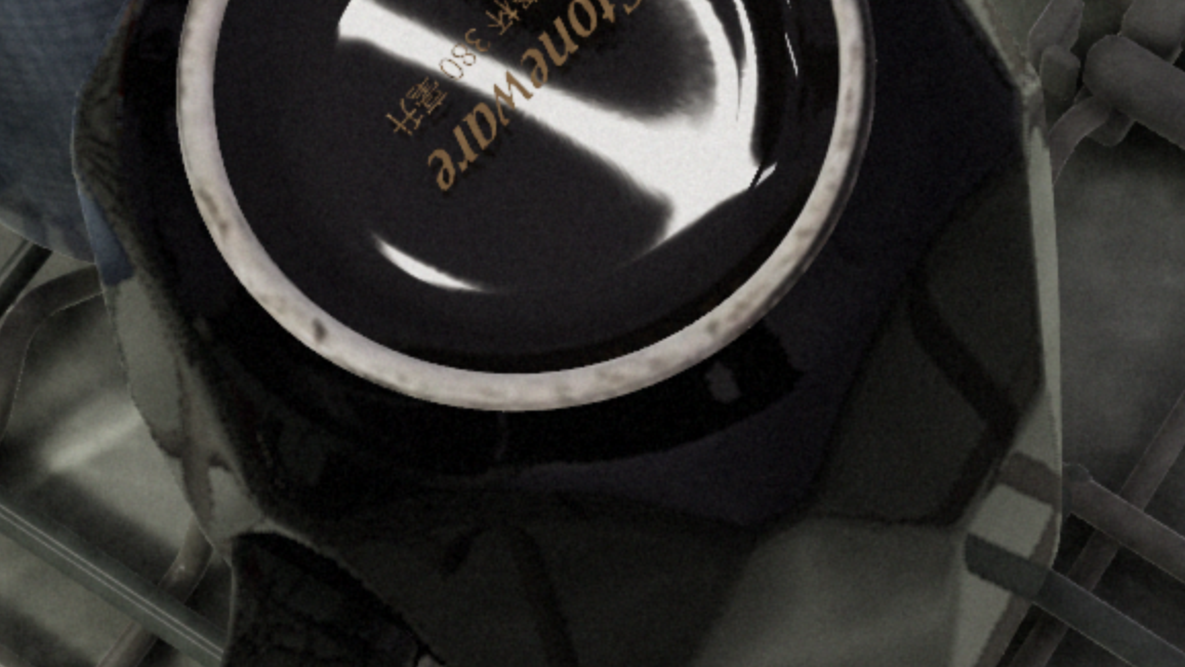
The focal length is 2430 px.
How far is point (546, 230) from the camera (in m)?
0.167
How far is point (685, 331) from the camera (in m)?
0.161
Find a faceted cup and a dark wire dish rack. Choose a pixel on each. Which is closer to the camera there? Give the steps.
Faceted cup: pixel (618, 351), depth ≈ 16.2 cm
Dark wire dish rack: pixel (1118, 68), depth ≈ 28.9 cm
Compare the depths: 16.2 < 28.9
Closer: faceted cup
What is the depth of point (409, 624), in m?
0.178
